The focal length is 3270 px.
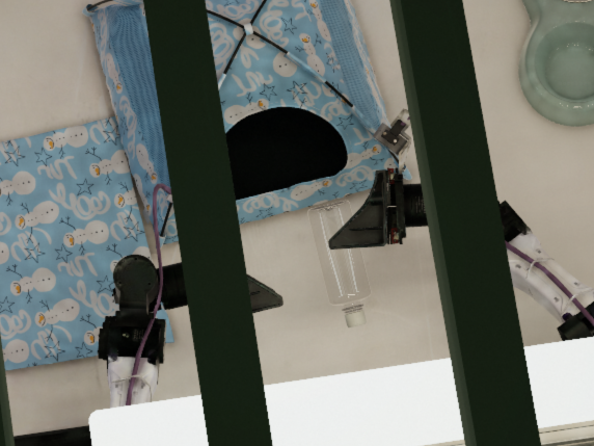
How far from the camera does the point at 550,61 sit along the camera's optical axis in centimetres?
471.2

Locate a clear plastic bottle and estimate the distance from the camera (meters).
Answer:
(348, 276), 4.336 meters

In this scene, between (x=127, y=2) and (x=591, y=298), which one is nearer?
(x=591, y=298)

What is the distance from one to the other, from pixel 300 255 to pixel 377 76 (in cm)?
29.1

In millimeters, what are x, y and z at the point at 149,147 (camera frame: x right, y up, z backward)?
(-208, 107, -4602)

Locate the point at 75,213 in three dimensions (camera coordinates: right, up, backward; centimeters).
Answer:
(-31.6, 1.3, -465.7)

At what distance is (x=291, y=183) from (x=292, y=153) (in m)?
0.045

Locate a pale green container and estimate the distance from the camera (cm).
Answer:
(586,67), 471.0 cm

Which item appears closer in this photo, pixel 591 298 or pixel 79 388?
pixel 591 298

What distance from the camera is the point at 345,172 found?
4.612 meters

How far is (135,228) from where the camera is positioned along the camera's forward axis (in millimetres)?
4649

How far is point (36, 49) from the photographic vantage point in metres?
4.740

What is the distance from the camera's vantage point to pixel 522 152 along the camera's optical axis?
4684 millimetres

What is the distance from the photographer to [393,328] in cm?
460.9

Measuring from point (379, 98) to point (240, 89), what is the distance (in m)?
0.280

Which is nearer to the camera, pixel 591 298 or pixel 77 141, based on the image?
pixel 591 298

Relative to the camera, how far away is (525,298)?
4619 mm

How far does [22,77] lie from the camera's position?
15.509ft

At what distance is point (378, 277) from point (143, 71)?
0.441 m
